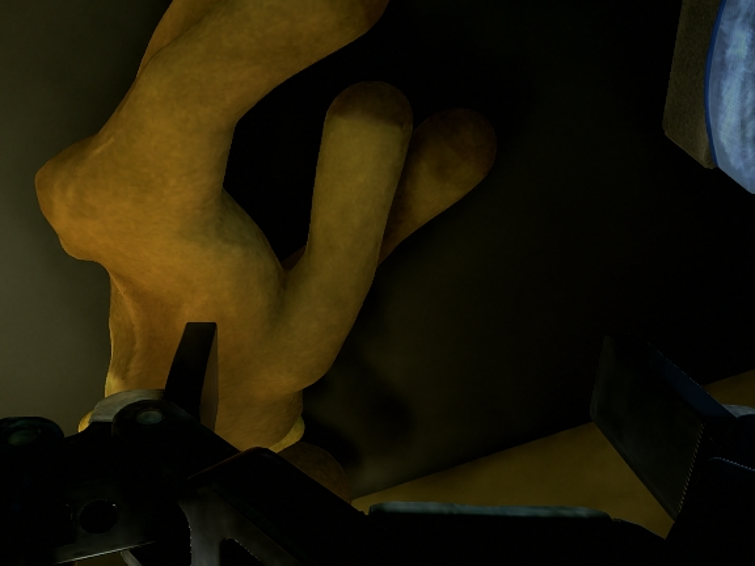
### Determine which is closer to the fingertips between the spot at column 7, row 70 and the spot at column 500, row 267.
a: the spot at column 7, row 70 b: the spot at column 500, row 267
b: the spot at column 500, row 267

